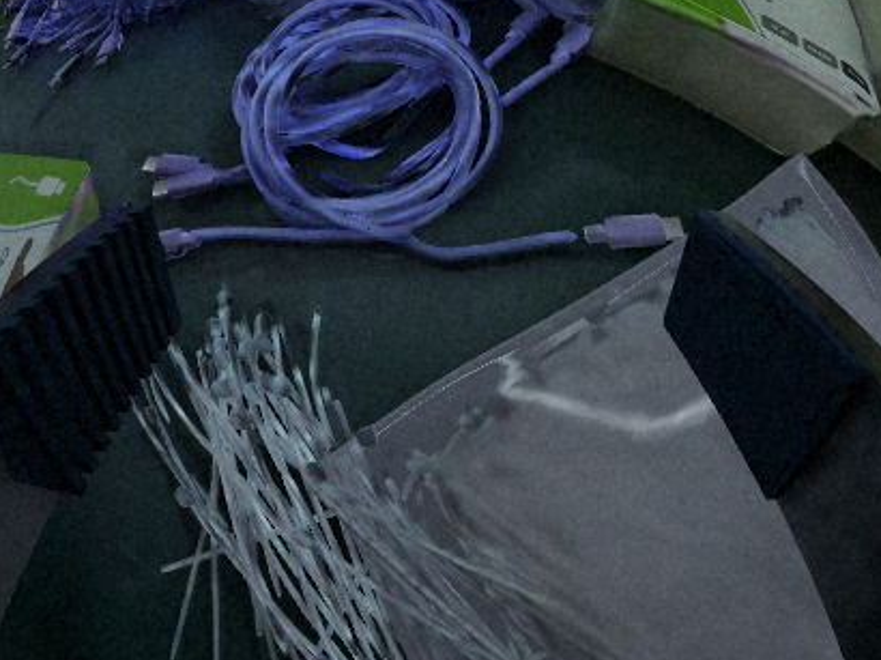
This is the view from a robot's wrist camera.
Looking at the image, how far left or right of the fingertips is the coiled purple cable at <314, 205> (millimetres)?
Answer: Left: 32 millimetres
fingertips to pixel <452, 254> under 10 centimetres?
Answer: Yes
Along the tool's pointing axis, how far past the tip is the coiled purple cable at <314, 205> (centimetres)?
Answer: 6.9 centimetres
